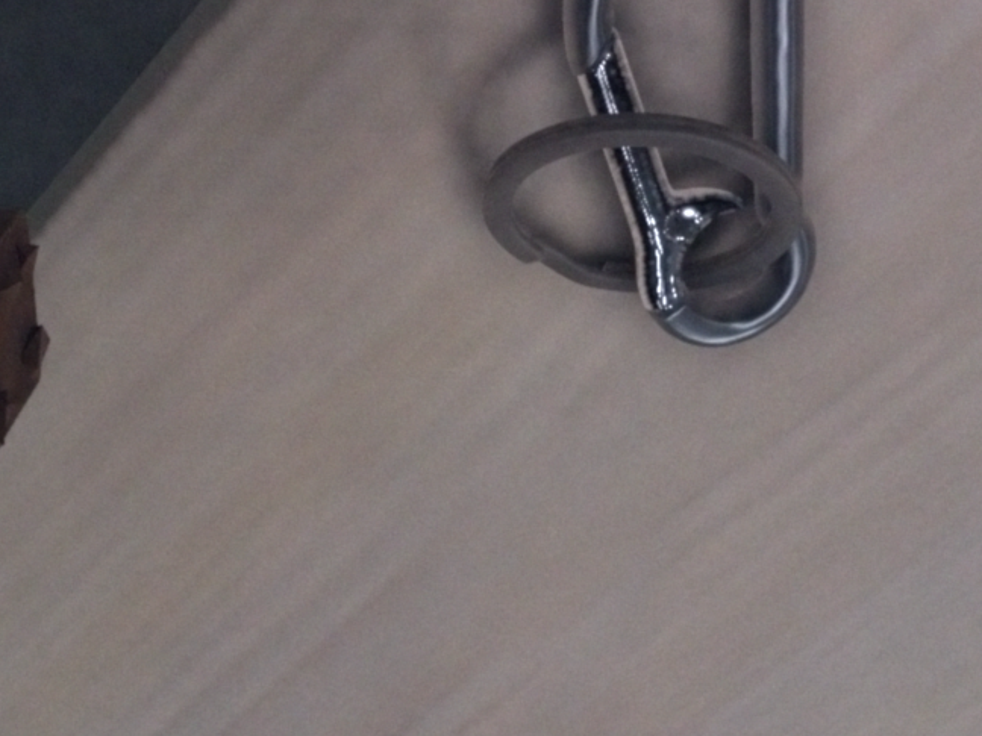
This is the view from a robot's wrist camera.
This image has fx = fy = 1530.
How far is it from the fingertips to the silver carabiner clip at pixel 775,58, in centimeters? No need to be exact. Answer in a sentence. Measured from the fingertips, the silver carabiner clip at pixel 775,58 is 5 cm away.
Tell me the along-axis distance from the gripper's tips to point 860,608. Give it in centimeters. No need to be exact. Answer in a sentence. Projected onto the approach axis, the distance from the fingertips to point 860,608 comes to 6 cm.
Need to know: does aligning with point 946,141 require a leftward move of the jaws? No.
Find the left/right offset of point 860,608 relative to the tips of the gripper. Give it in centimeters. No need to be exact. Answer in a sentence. The left-right offset of point 860,608 with respect to the end effector is 4 cm right.
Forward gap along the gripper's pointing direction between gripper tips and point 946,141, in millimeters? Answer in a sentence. The remaining forward travel before the fingers are even with point 946,141 is 54 mm.
